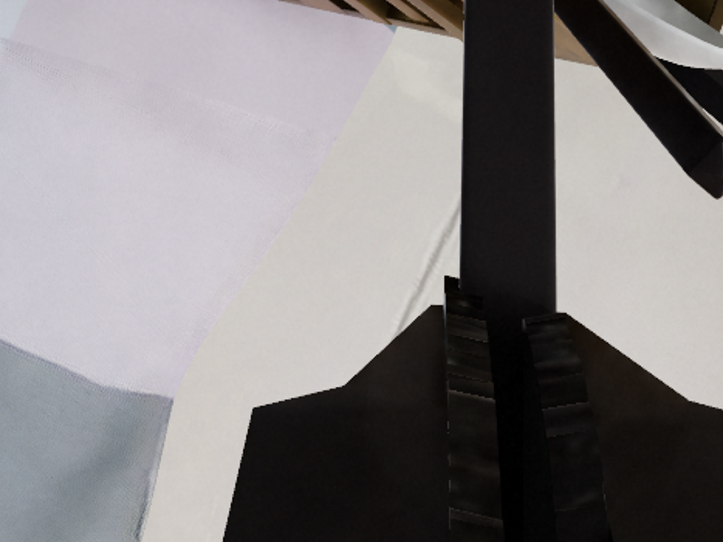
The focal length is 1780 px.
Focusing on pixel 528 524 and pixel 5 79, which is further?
pixel 5 79

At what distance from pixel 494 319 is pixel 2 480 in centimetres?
33.3

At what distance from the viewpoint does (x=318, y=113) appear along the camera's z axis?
0.491 meters

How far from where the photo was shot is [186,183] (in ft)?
1.529

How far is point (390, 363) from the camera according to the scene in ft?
0.365

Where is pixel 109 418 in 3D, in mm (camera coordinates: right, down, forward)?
(-66, 39, 464)

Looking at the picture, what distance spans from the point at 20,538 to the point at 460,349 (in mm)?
352

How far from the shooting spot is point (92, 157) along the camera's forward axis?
443 mm

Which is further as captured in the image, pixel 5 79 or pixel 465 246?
pixel 5 79

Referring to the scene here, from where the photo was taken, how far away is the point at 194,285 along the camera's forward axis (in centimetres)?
48.0

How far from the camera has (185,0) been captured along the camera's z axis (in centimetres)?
45.4

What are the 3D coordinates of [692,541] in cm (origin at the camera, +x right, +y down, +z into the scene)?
(1.6, 1.3, 8.6)

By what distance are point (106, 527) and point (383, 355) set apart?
359mm

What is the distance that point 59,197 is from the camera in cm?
43.8

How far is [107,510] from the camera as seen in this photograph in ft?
1.514

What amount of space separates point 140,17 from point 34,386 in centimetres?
9.6

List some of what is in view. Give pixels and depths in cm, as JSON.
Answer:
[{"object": "black chopstick", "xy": [722, 95], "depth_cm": 35.4}]
